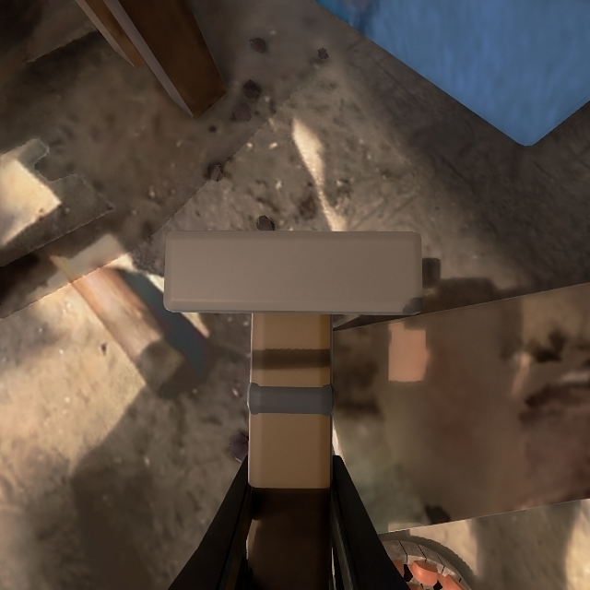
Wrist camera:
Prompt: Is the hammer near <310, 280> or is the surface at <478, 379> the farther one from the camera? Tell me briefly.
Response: The surface at <478, 379> is further.

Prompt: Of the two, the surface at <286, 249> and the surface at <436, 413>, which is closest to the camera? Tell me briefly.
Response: The surface at <286, 249> is closer.

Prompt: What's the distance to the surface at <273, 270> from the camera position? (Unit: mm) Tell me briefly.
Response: It's roughly 84 millimeters from the lens.

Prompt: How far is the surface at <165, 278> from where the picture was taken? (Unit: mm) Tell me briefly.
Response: The camera is 85 millimeters from the surface at <165, 278>.

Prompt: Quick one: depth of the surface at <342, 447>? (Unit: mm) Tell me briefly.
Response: Looks like 158 millimeters.

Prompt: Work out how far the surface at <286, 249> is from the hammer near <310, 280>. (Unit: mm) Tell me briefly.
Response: I get 12 millimeters.

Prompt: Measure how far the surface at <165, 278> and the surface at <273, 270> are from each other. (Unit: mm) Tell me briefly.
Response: Approximately 33 millimeters.

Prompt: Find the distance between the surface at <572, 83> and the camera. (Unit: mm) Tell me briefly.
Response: Around 216 millimeters.

